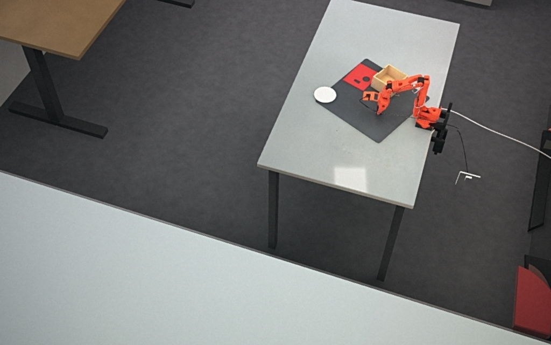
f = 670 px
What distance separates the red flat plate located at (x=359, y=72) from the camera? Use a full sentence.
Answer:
Seen from the camera, the red flat plate located at (x=359, y=72) lies at a depth of 3.28 m.
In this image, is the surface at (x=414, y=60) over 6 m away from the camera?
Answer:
no
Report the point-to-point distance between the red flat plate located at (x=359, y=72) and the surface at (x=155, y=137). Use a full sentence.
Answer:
distance from the red flat plate located at (x=359, y=72) to the surface at (x=155, y=137) is roughly 1.37 m
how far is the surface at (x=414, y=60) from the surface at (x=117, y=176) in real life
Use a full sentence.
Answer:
Measured in 3D, the distance from the surface at (x=117, y=176) to the surface at (x=414, y=60) is 1.77 m.
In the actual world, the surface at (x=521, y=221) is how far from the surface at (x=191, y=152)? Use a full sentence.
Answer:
The Euclidean distance from the surface at (x=521, y=221) to the surface at (x=191, y=152) measures 1.90 m.
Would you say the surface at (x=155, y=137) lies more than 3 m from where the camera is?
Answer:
yes
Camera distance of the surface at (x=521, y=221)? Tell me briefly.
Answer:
The scene depth at the surface at (x=521, y=221) is 3.67 m.
